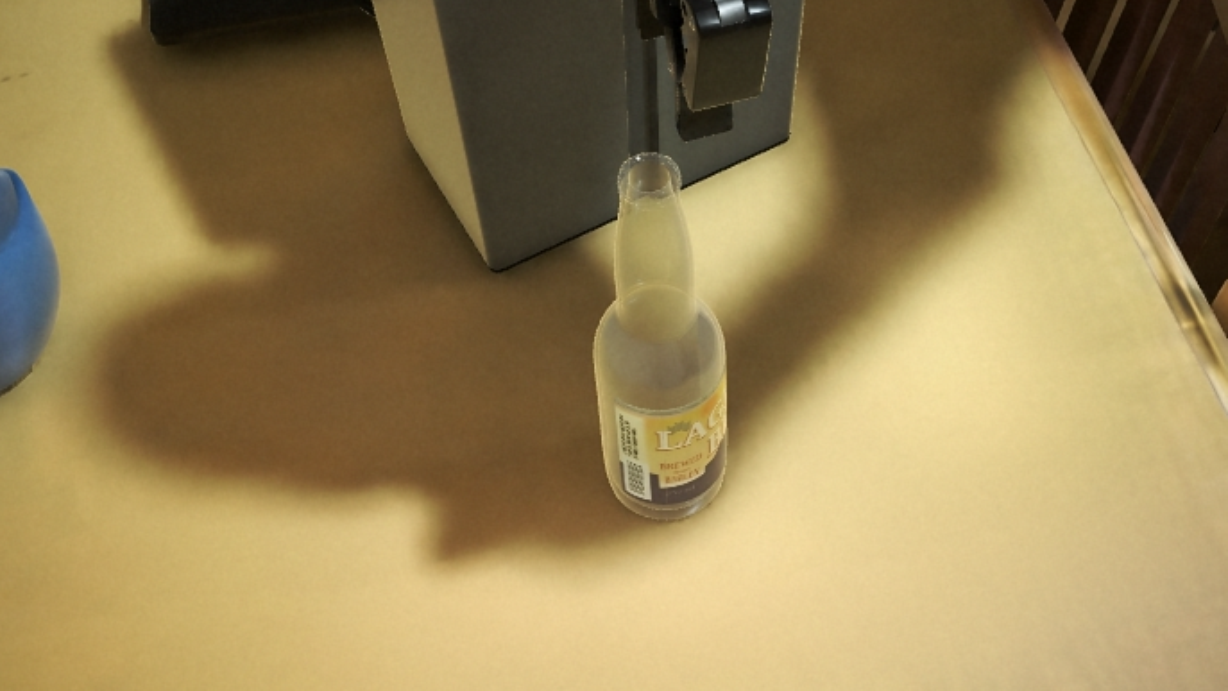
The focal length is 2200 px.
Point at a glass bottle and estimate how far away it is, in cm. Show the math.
Location: (670, 401)
Edges: (596, 335), (722, 335)
Size in pixels = 722 - 596 = 126 px
Physical size ~ 5.8 cm
Distance from the camera = focal length * physical size / size in pixels = 2200 * 5.8 / 126 = 101.3 cm
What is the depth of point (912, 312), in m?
1.15
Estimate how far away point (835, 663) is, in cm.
104.0
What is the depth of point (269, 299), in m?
1.19
